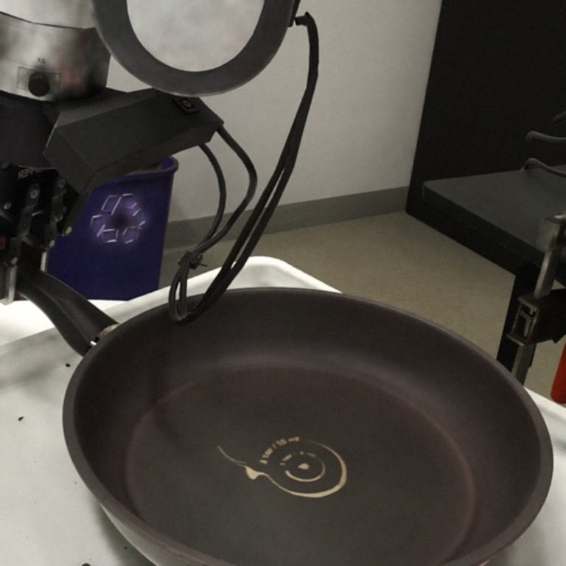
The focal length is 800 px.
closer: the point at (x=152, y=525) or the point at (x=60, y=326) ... point at (x=152, y=525)
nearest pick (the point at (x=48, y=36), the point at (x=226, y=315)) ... point at (x=48, y=36)
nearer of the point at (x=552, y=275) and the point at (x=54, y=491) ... point at (x=54, y=491)
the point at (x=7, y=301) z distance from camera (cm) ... 60
